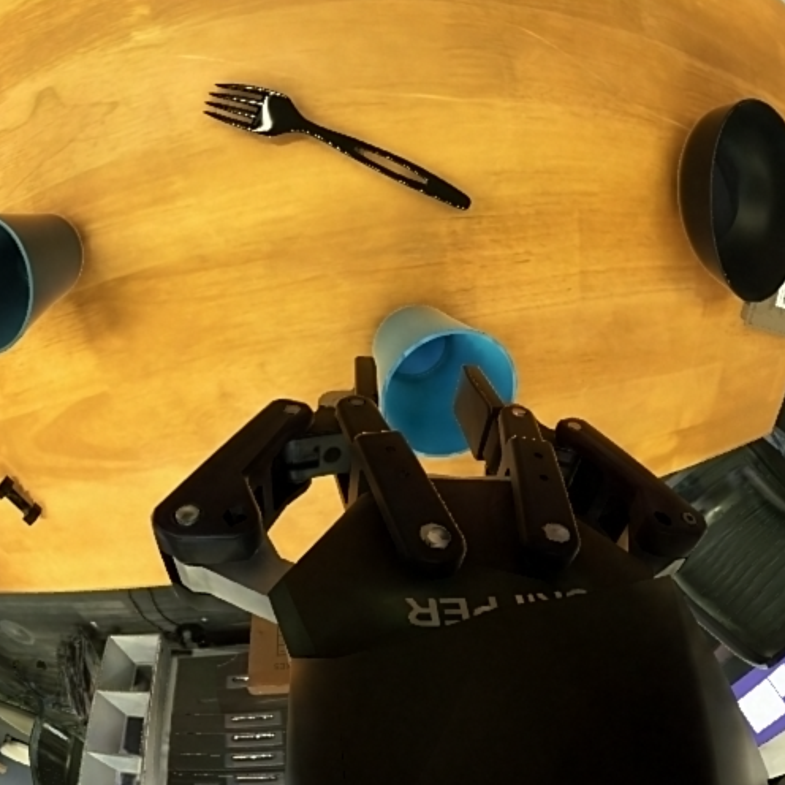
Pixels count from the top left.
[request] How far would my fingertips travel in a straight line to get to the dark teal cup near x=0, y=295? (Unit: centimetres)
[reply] 26.0 centimeters
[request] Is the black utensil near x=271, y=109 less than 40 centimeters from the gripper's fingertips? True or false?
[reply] True
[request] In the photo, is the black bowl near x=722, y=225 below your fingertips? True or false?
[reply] False
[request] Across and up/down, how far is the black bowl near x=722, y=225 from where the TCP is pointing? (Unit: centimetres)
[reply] Right by 31.9 centimeters, up by 9.5 centimeters
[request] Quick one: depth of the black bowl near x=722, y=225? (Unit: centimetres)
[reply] 25.8 centimeters
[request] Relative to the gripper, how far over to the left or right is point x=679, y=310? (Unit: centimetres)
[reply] Right by 28.0 centimeters
